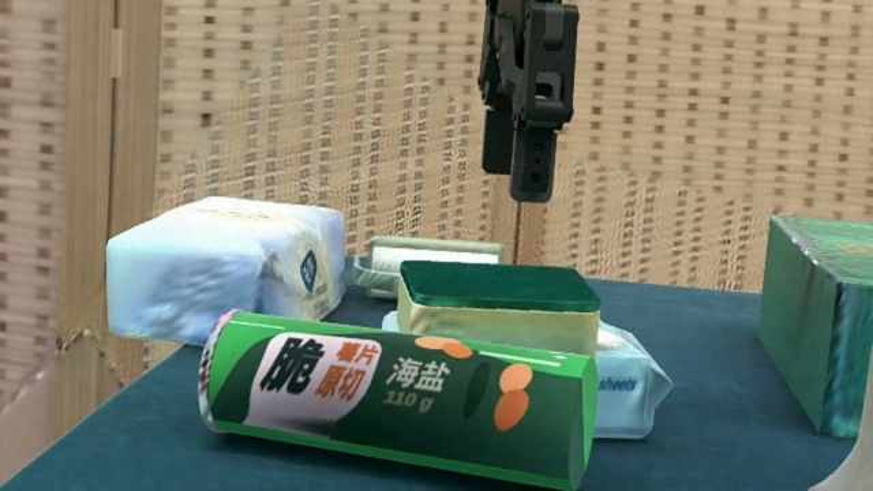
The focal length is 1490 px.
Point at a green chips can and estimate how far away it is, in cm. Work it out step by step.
Position in the image: (370, 412)
Endpoints: (211, 362), (594, 426)
Size in pixels = sqrt((594 - 211)^2 + (426 - 362)^2) = 388 px
True size: about 20.1 cm
Depth = focal length * true size / size in pixels = 1490 * 20.1 / 388 = 77.2 cm
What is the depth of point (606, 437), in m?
0.85
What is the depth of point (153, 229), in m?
1.02
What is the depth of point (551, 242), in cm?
175.5
